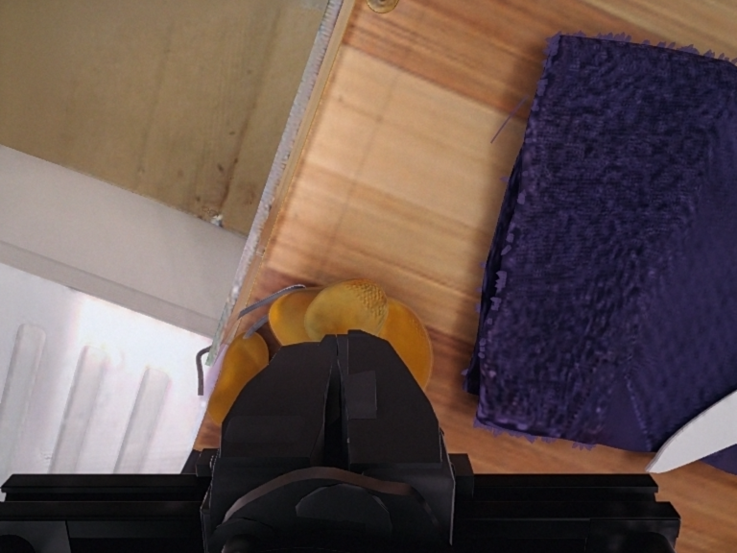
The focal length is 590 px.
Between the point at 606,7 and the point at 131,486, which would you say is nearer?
the point at 131,486

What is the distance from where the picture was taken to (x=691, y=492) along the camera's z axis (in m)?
0.18

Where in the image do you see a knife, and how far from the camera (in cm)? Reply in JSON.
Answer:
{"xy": [699, 434], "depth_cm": 16.4}

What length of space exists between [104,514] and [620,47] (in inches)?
5.31

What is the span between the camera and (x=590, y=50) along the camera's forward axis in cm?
13.2

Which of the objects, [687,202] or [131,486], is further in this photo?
[687,202]

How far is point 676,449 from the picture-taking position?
16.6 cm

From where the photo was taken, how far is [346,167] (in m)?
0.15

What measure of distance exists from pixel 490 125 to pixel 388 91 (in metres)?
0.03

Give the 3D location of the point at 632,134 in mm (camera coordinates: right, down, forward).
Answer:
(61, -32, 136)

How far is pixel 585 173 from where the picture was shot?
13.9 cm

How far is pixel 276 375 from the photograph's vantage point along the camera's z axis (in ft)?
0.34

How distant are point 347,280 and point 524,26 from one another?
74 mm

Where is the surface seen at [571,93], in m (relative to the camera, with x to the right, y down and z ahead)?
(0.046, -0.041, 0.134)

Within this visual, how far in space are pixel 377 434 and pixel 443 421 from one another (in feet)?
0.31

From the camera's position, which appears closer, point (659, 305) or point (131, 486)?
point (131, 486)

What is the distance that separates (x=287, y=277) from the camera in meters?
0.16

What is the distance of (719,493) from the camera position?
0.18m
